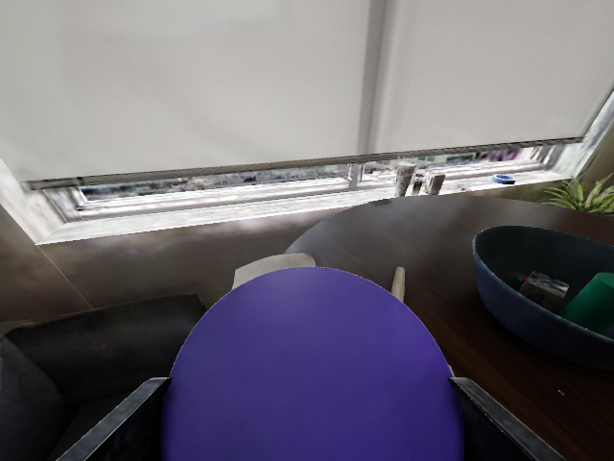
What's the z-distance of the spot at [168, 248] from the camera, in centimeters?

83 cm.

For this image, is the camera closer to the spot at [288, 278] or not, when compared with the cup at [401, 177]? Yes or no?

Yes.

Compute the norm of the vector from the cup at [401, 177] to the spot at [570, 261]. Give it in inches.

28 in.

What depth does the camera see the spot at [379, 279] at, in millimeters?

292 mm.

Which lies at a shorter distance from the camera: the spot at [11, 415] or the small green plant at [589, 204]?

The spot at [11, 415].

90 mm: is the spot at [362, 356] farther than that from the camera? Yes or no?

No.

